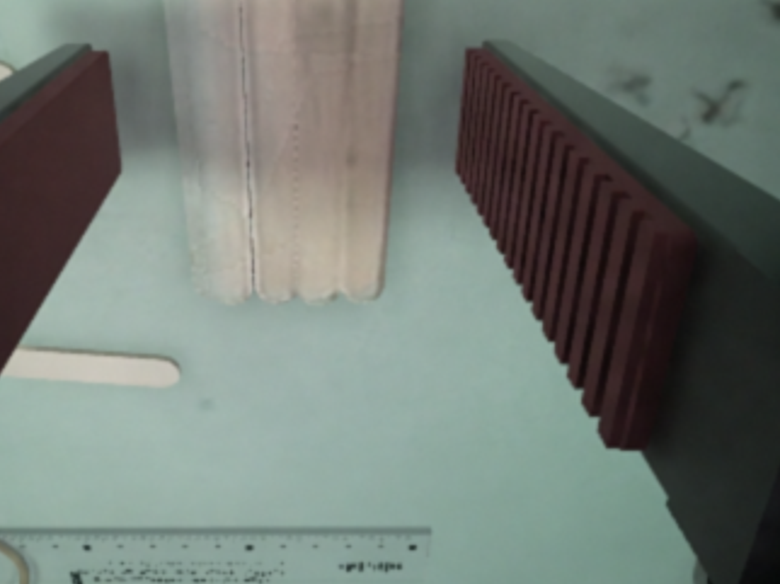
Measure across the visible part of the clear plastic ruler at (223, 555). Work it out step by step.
Physical size ≈ 12.8 cm
Edge pixels: (17, 558), (428, 554)
Apparent size = √((428 - 17)² + (558 - 554)²) = 411 px
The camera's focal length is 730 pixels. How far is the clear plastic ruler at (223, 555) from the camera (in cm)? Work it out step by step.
Depth = focal length · physical size / apparent size = 730 · 12.8 / 411 = 22.7 cm
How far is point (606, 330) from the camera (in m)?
0.06
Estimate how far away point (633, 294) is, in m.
0.06
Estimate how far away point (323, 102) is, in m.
0.14
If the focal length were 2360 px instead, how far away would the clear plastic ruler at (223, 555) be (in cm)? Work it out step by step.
Depth = focal length · physical size / apparent size = 2360 · 12.8 / 411 = 73.5 cm
